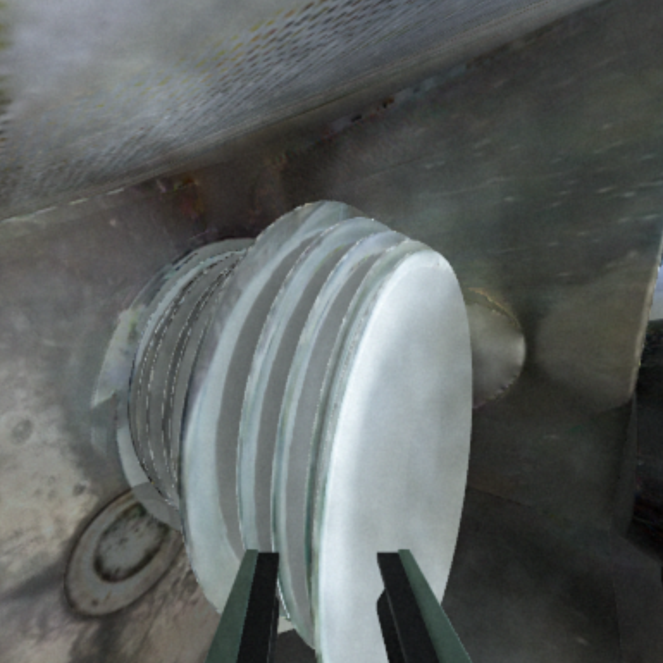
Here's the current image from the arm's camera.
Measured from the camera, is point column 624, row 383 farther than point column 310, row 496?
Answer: Yes.
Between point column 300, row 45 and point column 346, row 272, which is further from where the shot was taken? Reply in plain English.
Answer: Of the two, point column 346, row 272 and point column 300, row 45, the farther is point column 346, row 272.
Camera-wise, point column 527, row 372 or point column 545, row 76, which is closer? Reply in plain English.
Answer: For point column 527, row 372 versus point column 545, row 76, closer to the camera is point column 545, row 76.
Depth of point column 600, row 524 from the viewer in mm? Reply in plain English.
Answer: The image puts point column 600, row 524 at a depth of 400 millimeters.
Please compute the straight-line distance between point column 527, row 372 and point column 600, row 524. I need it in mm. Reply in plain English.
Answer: The straight-line distance between point column 527, row 372 and point column 600, row 524 is 225 millimeters.
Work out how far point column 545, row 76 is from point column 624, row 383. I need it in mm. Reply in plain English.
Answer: The segment joining point column 545, row 76 and point column 624, row 383 has a length of 253 millimeters.
